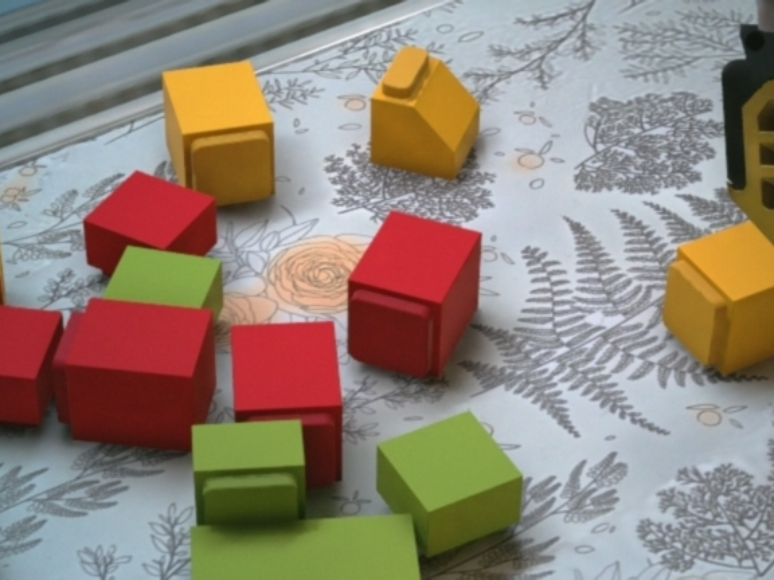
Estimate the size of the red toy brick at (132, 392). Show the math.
Physical span ≈ 4.4 cm
Endpoints: (127, 445), (141, 302)
Apparent span = √((141 - 127)² + (445 - 302)²) = 144 px
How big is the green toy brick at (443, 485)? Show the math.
Physical span ≈ 3.9 cm
Endpoints: (389, 507), (510, 460)
Apparent span = √((510 - 389)² + (507 - 460)²) = 130 px
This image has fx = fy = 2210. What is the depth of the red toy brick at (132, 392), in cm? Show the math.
Depth = focal length · physical span / apparent span = 2210 · 4.4 / 144 = 67.5 cm
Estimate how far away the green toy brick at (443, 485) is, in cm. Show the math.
Depth = focal length · physical span / apparent span = 2210 · 3.9 / 130 = 66.3 cm
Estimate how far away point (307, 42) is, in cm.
85.7
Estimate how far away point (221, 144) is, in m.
0.751
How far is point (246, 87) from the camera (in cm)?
77.2
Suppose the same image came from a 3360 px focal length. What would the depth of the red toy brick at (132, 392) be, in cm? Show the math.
Depth = focal length · physical span / apparent span = 3360 · 4.4 / 144 = 102.7 cm
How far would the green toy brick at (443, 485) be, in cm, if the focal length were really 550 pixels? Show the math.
Depth = focal length · physical span / apparent span = 550 · 3.9 / 130 = 16.5 cm
